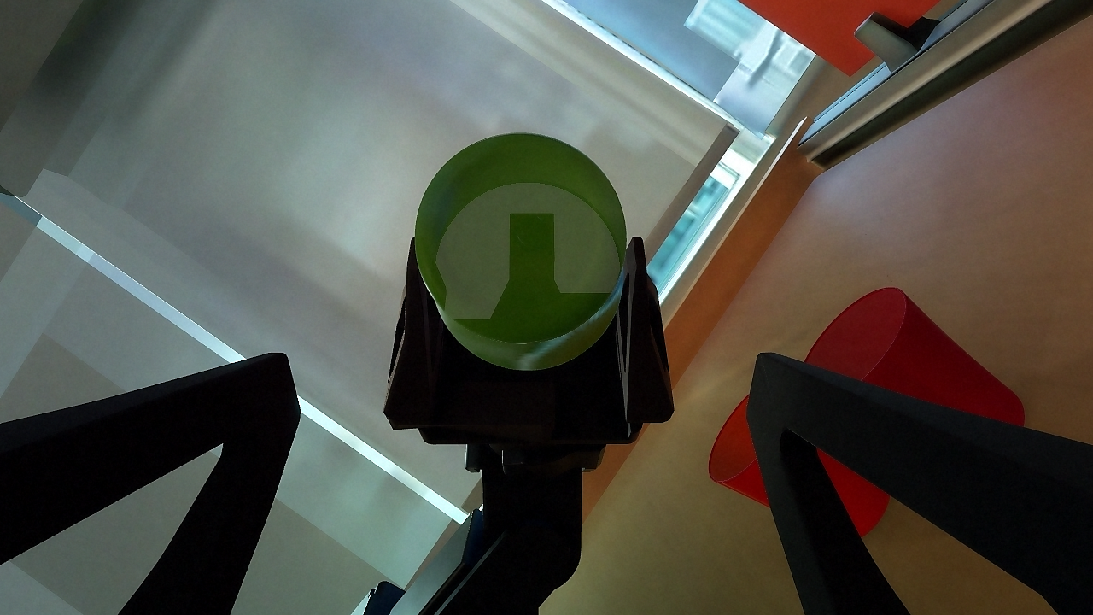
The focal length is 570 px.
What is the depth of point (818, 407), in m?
0.078
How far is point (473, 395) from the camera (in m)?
0.247
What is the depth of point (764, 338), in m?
0.684
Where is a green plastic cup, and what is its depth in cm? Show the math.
Position in the image: (527, 234)
Opposite edges: (416, 251), (625, 251)
Apparent size = 625 - 416 = 209 px
True size ~ 5.4 cm
Distance from the camera = focal length * true size / apparent size = 570 * 5.4 / 209 = 14.7 cm
